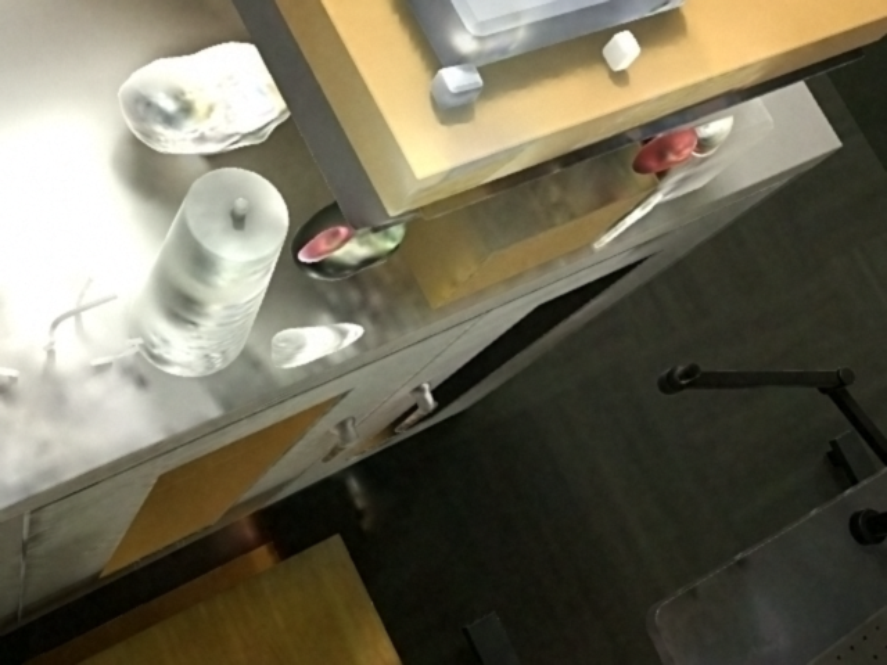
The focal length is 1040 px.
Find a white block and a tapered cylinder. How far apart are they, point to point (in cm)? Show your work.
White block: pixel (616, 56), depth ≈ 63.7 cm
Tapered cylinder: pixel (225, 223), depth ≈ 61.5 cm
Gap across the image ≈ 25.8 cm
Depth gap = 63.7 − 61.5 = 2.2 cm
Straight-line distance = √(gap across the image² + depth gap²) = √(25.8² + 2.2²) = 25.9 cm
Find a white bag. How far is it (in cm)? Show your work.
Pixel: (215, 96)
Opposite edges: (191, 55), (215, 153)
Apparent size = √((215 − 191)² + (153 − 55)²) = 101 px
Actual size ≈ 7.5 cm
Distance from the camera = focal length × actual size ÷ apparent size = 1040 × 7.5 ÷ 101 = 77.2 cm
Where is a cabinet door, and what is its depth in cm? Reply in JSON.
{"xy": [203, 502], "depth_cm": 129.2}
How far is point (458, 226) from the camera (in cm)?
78.5
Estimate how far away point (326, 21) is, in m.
0.59
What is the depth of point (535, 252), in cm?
85.4
